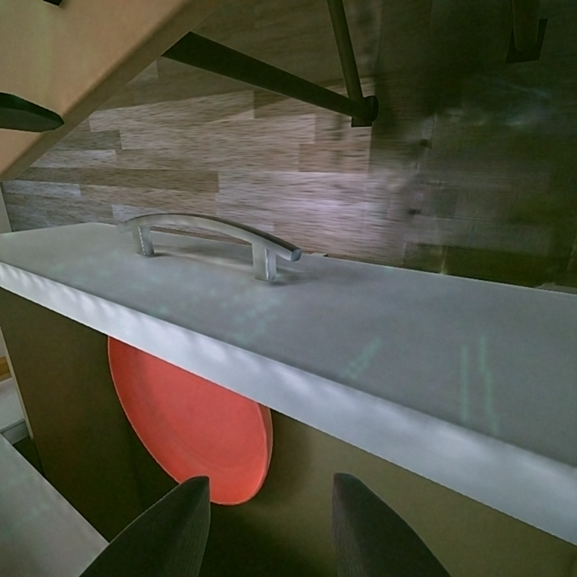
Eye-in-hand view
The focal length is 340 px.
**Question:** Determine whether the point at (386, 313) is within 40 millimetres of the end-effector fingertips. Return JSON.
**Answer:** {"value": false}

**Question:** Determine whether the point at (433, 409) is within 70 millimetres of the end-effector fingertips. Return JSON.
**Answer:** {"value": true}

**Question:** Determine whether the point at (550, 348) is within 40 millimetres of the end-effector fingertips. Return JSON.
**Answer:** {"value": false}

